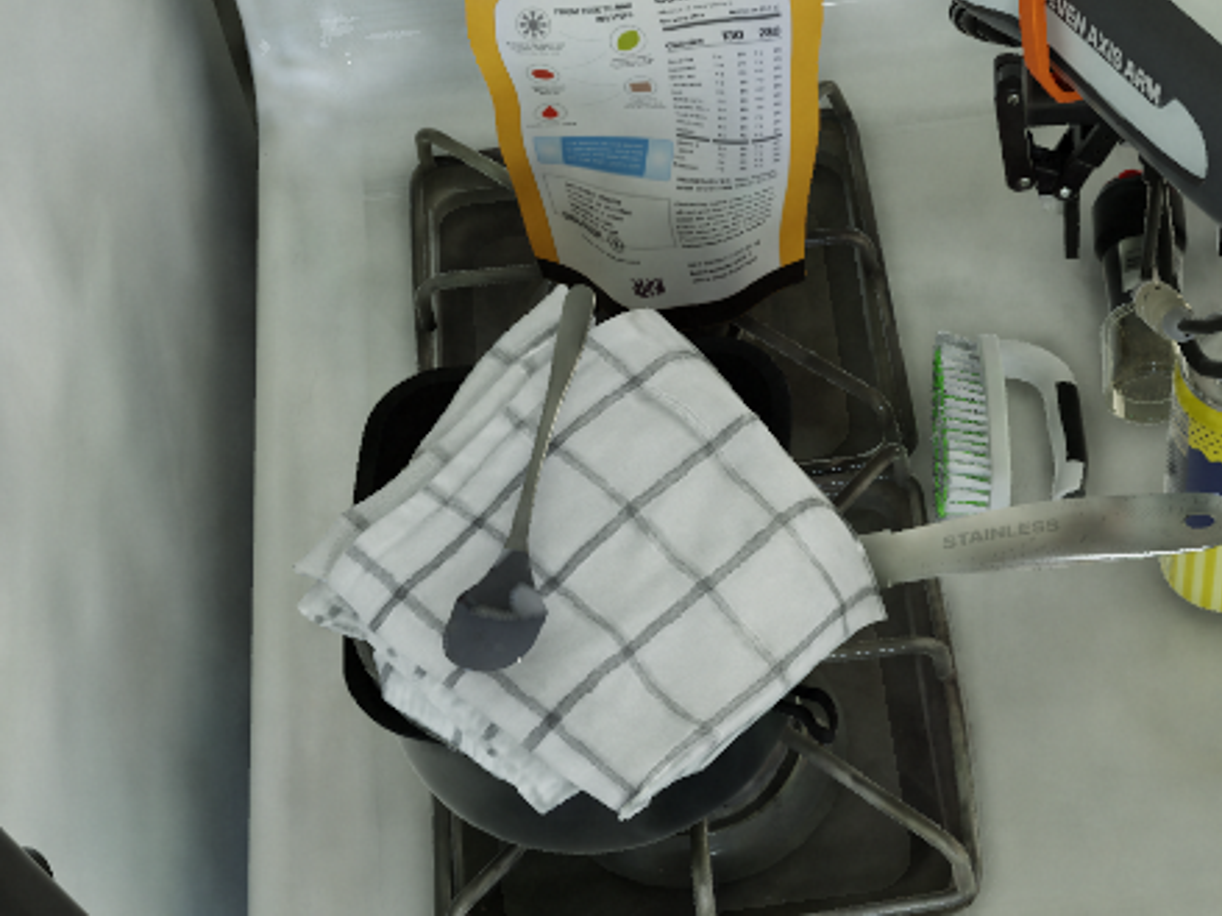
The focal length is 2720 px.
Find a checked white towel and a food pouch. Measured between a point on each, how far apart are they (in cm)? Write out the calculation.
Checked white towel: pixel (652, 608), depth ≈ 96.2 cm
Food pouch: pixel (655, 101), depth ≈ 114.2 cm
Difference across the image ≈ 20.1 cm
Depth difference = 114.2 - 96.2 = 18.0 cm
Straight-line distance = √(difference across the image² + depth difference²) = √(20.1² + 18.0²) = 27.0 cm
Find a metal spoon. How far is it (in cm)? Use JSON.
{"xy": [519, 611], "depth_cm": 96.1}
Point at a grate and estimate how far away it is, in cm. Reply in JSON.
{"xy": [945, 672], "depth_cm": 113.6}
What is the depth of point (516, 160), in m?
1.171
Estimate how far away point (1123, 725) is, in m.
1.133
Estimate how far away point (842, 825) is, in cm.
113.2
